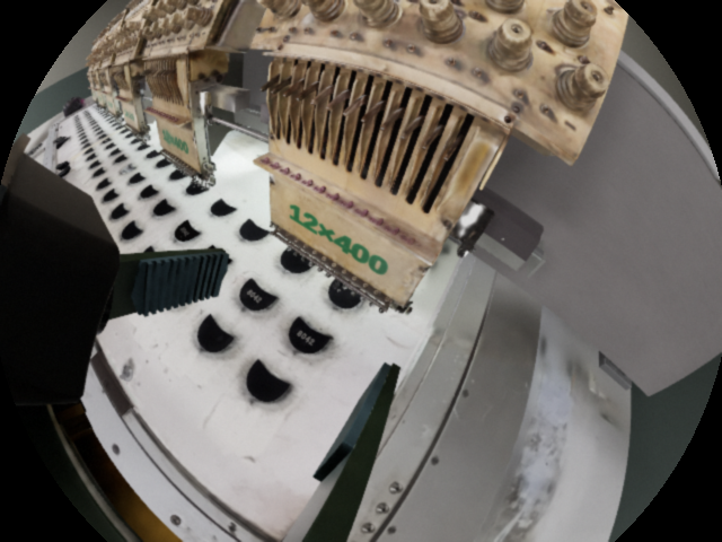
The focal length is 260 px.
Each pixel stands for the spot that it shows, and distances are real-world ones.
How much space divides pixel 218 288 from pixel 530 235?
23.4 cm

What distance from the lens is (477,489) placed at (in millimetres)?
214

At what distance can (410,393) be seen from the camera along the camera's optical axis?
29.3cm

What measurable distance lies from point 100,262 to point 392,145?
19.6 cm

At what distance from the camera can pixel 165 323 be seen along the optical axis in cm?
27.8

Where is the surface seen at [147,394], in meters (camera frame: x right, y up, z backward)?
(-0.269, -0.155, -0.214)

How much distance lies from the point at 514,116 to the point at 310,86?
0.489ft

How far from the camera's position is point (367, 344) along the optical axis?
335 millimetres

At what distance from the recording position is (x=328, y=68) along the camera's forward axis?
0.153 metres

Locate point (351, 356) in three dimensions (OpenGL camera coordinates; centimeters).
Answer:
(-1.2, -11.1, -32.0)

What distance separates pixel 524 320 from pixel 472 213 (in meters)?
0.325

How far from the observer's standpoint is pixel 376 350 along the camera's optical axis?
33.2 centimetres

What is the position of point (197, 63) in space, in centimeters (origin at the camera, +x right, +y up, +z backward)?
(-23.1, 29.3, -22.4)

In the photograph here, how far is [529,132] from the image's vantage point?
11.8cm

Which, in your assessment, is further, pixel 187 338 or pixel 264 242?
pixel 264 242

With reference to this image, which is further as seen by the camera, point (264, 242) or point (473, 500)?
point (264, 242)

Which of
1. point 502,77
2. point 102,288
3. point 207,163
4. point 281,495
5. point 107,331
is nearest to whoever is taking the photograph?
point 102,288

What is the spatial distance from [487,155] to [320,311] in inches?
11.20

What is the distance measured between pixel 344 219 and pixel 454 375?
9.89 inches

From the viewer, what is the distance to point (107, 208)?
14.34 inches

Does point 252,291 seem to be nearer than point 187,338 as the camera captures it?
No

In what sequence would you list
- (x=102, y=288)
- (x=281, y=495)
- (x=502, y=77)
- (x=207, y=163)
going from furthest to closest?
1. (x=207, y=163)
2. (x=281, y=495)
3. (x=502, y=77)
4. (x=102, y=288)

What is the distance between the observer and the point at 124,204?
0.381 metres
